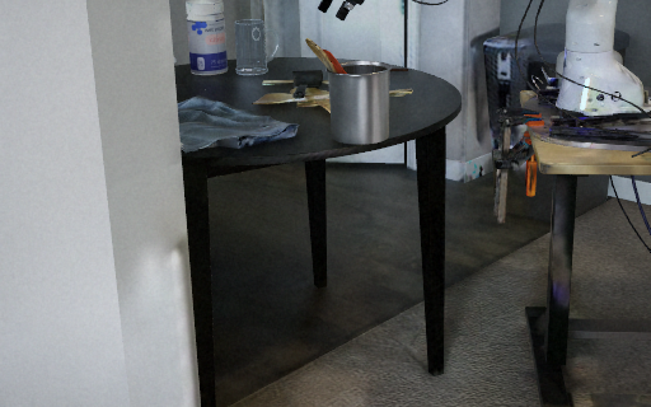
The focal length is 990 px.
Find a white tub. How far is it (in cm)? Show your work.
Pixel: (200, 18)
Edges: (188, 38), (226, 35)
Apparent size = sqrt((226 - 188)**2 + (38 - 35)**2) = 38 px
Actual size ~ 10.9 cm
Distance from the camera = focal length * actual size / apparent size = 990 * 10.9 / 38 = 284.0 cm
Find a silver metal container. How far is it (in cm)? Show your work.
Pixel: (347, 93)
Edges: (329, 103), (388, 103)
Apparent size = 388 - 329 = 59 px
Actual size ~ 13.0 cm
Distance from the camera = focal length * actual size / apparent size = 990 * 13.0 / 59 = 218.1 cm
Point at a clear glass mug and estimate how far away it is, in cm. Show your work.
Pixel: (254, 47)
Edges: (257, 19), (257, 75)
Apparent size = 75 - 19 = 56 px
Actual size ~ 16.8 cm
Distance from the camera = focal length * actual size / apparent size = 990 * 16.8 / 56 = 297.0 cm
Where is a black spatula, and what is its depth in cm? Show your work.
Pixel: (317, 80)
Edges: (292, 84), (321, 84)
Apparent size = 321 - 292 = 29 px
Actual size ~ 8.1 cm
Distance from the camera = focal length * actual size / apparent size = 990 * 8.1 / 29 = 276.5 cm
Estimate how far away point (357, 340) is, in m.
2.935
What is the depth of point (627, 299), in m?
3.142
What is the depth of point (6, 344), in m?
1.404
